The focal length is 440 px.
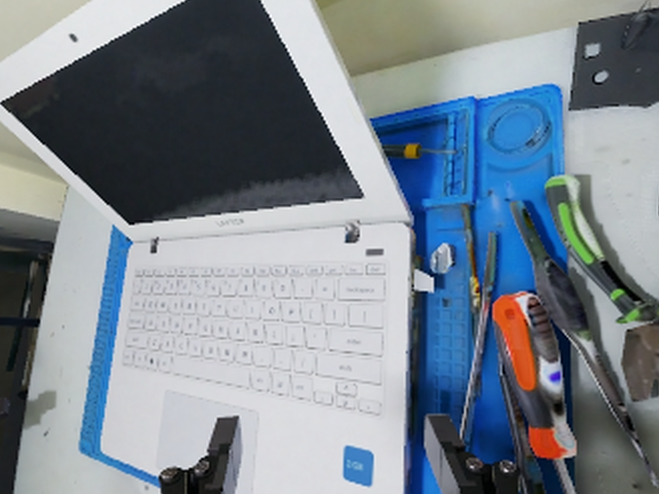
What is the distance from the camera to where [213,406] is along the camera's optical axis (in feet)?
1.103

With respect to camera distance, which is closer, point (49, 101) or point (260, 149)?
point (260, 149)

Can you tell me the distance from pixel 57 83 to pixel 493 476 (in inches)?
12.91

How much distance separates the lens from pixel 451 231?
0.287m

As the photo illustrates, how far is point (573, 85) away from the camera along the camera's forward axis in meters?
0.265

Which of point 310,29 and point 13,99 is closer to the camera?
point 310,29

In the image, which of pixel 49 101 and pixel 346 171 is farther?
pixel 49 101

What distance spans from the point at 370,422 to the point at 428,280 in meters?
0.093

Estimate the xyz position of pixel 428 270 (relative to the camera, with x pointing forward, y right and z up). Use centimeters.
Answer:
(29.0, 6.3, -1.5)

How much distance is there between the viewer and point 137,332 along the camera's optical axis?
40.2cm

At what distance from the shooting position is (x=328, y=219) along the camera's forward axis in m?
0.309

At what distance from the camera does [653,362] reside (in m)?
0.218

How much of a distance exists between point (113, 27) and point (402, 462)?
292 millimetres

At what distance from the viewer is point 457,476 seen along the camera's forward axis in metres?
0.139

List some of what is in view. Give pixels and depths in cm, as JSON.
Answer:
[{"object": "white laptop", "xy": [236, 61], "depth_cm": 22.6}]

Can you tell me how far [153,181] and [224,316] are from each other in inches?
4.76

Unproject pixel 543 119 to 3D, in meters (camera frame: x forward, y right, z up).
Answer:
(0.268, 0.125, 0.076)

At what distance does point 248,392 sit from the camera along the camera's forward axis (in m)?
0.321
